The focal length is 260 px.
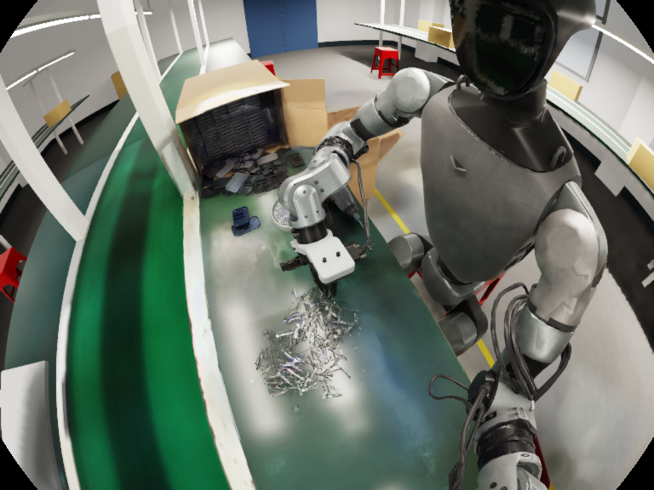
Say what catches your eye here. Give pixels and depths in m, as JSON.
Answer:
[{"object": "brown cardboard box", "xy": [310, 103], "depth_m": 0.655}, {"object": "grey electric screwdriver", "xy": [341, 202], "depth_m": 0.588}]

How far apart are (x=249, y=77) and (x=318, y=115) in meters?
0.24

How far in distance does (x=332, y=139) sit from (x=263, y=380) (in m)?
0.42

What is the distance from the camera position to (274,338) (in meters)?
0.44

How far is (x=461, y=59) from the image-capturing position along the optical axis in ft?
0.55

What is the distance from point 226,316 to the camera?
0.46 metres

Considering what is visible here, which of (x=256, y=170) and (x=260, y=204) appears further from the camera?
(x=256, y=170)

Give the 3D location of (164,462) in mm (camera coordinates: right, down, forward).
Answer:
(-288, 386, 283)

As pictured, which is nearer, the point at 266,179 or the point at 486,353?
the point at 266,179

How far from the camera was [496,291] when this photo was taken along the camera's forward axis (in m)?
1.25

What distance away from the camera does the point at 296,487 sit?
0.28 metres

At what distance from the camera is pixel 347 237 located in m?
0.57

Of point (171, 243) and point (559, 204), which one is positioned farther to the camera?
point (171, 243)

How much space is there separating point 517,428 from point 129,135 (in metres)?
1.68

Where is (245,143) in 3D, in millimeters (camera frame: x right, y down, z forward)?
(-256, -320, 752)

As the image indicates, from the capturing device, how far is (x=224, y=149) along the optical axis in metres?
0.73

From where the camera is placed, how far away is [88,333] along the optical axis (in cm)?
41.9

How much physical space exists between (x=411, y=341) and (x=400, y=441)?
177 mm
